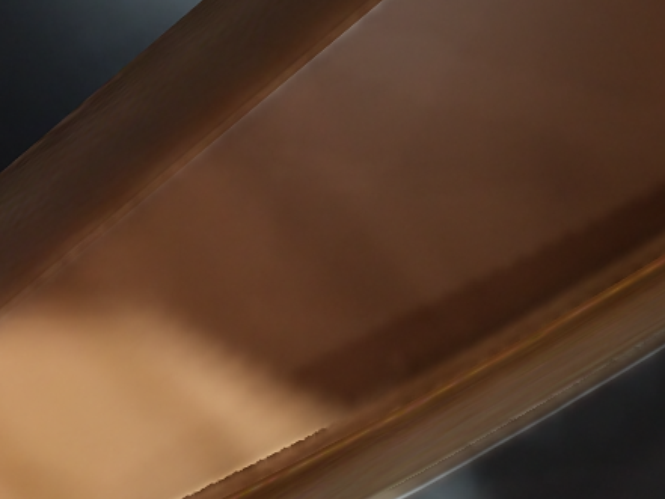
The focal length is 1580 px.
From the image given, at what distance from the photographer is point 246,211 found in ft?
0.44

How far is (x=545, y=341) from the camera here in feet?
0.46

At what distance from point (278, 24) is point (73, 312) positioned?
1.17 inches

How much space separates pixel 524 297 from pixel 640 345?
1.3 centimetres

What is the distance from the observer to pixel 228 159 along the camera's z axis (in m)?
0.13

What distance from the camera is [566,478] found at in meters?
0.13

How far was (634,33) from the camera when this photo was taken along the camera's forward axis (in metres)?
0.14

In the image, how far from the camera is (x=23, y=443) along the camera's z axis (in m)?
0.14

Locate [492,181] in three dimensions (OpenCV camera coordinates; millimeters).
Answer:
(14, -6, 136)

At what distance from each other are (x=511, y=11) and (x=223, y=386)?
0.04 metres

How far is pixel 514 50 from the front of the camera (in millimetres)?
133

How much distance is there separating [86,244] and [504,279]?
0.120 ft

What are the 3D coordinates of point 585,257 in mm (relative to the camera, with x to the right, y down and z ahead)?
(22, 1, 140)

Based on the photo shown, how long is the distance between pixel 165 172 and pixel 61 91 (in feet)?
2.46

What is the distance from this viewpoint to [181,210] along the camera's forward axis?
132 millimetres

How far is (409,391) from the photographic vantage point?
14.1 cm

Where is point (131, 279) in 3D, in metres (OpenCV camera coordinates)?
(-0.017, 0.003, 0.133)
